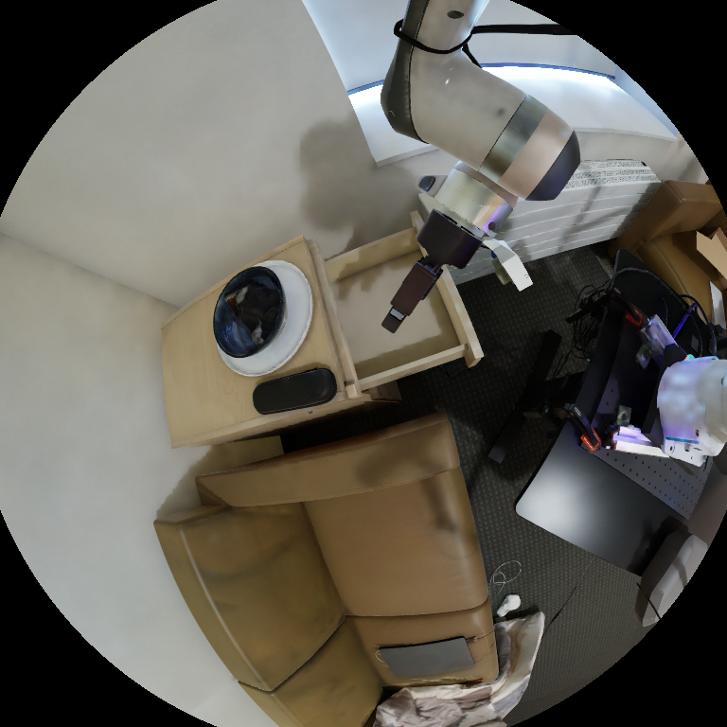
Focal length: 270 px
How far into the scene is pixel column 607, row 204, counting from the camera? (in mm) 568
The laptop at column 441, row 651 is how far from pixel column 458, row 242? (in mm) 1169
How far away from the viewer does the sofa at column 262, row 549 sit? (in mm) 550
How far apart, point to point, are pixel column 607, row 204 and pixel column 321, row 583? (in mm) 1628
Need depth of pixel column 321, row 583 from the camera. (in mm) 648
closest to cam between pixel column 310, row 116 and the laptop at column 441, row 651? pixel column 310, row 116
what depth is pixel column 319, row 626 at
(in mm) 545
